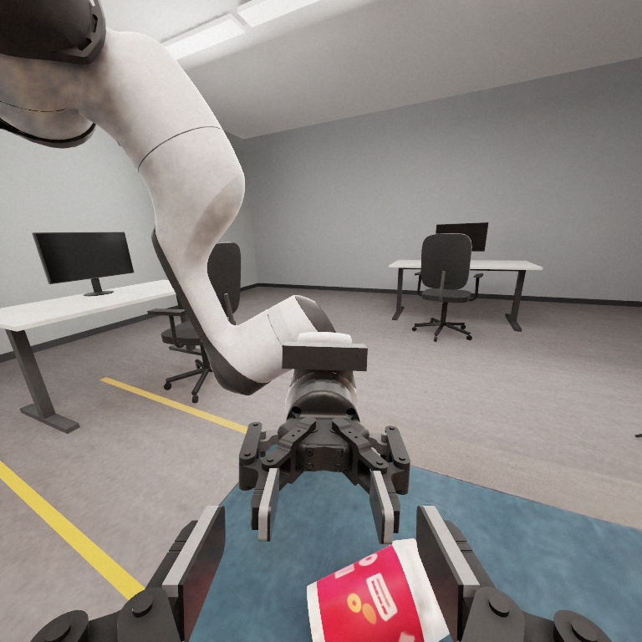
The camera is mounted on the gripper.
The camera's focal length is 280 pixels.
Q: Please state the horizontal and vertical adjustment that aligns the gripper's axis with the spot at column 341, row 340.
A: 0.9 in right, 2.3 in up
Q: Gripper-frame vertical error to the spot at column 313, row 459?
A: 1.0 in down
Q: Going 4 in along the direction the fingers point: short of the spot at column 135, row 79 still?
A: yes
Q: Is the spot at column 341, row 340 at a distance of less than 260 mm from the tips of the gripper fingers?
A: yes
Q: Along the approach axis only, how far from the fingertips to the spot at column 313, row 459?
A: 3.6 in
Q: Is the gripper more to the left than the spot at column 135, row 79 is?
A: no
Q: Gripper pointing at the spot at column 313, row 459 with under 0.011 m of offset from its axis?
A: no
